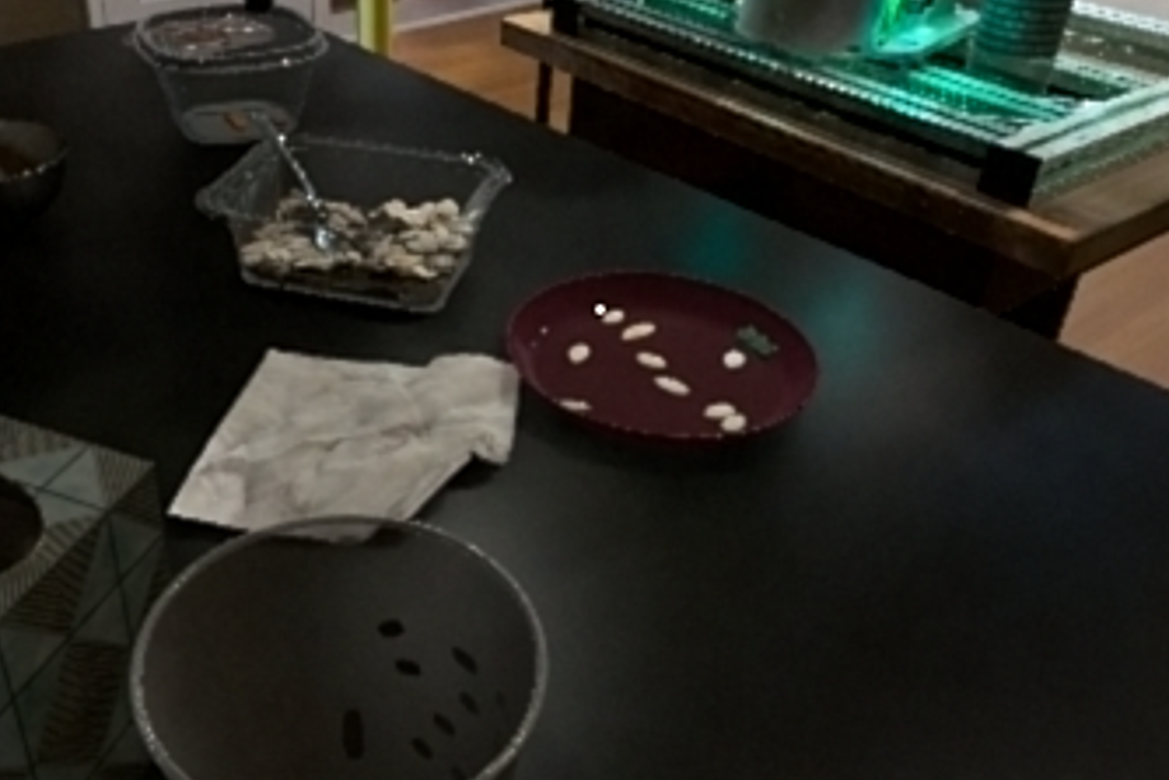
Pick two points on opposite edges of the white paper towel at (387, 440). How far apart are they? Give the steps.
Physical size ≈ 16.4 cm
Opposite edges: (210, 440), (511, 440)
Apparent size = 511 - 210 = 301 px
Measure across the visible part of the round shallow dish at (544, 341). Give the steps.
Physical size ≈ 18.3 cm
Opposite edges: (511, 360), (819, 360)
Apparent size = 819 - 511 = 308 px
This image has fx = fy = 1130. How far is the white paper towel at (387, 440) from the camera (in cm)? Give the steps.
Depth = focal length · physical size / apparent size = 1130 · 16.4 / 301 = 61.6 cm
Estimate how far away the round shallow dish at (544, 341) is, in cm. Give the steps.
Depth = focal length · physical size / apparent size = 1130 · 18.3 / 308 = 67.1 cm
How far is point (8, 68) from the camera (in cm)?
116.0
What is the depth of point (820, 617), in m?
0.52
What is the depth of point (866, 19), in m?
0.90
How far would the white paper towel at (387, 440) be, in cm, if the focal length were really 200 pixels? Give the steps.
Depth = focal length · physical size / apparent size = 200 · 16.4 / 301 = 10.9 cm
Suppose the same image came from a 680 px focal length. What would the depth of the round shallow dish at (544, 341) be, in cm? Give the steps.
Depth = focal length · physical size / apparent size = 680 · 18.3 / 308 = 40.4 cm
